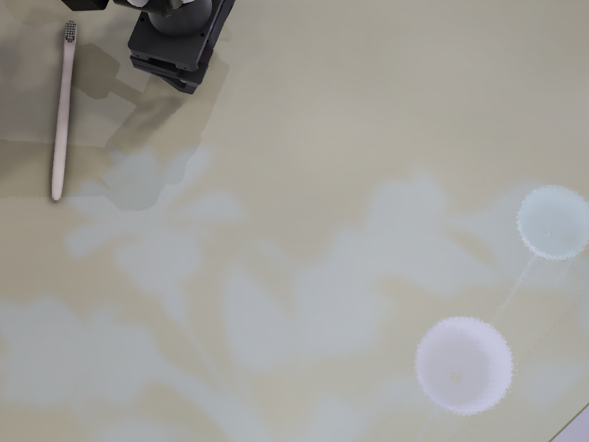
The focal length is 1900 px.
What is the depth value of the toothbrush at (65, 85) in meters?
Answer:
1.75 m
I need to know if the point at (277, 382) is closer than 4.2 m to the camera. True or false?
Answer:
true
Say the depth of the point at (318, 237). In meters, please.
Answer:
1.73 m
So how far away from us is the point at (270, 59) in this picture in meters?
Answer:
1.79 m
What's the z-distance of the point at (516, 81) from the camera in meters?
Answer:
1.80 m
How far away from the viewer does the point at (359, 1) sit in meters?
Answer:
1.82 m
